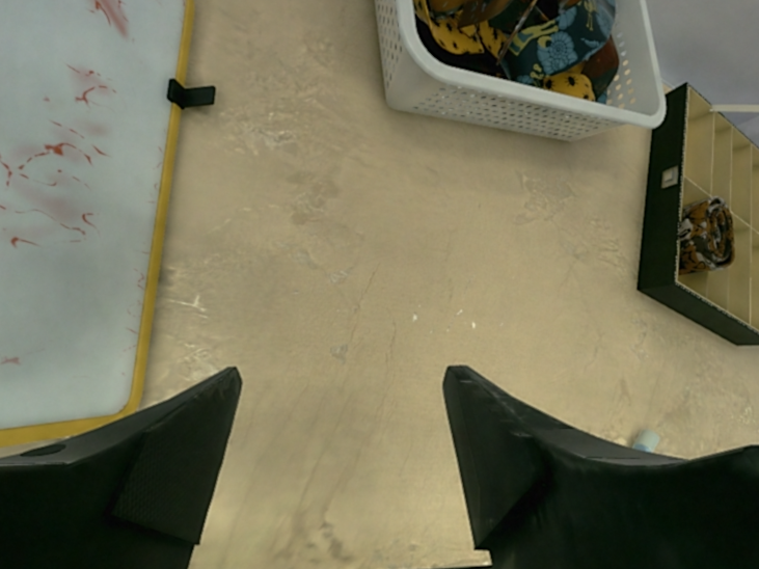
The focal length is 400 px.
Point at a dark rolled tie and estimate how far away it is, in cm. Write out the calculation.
Pixel: (710, 244)
Edges: (706, 199), (706, 272)
Span in pixels = 272 − 199 = 73 px
True span ≈ 9.5 cm
Distance = focal length × true span ÷ span in pixels = 400 × 9.5 ÷ 73 = 52.1 cm
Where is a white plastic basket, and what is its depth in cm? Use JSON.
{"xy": [413, 83], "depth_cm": 36.3}
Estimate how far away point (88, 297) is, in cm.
24.6
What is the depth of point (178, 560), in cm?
10.5
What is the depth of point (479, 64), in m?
0.465
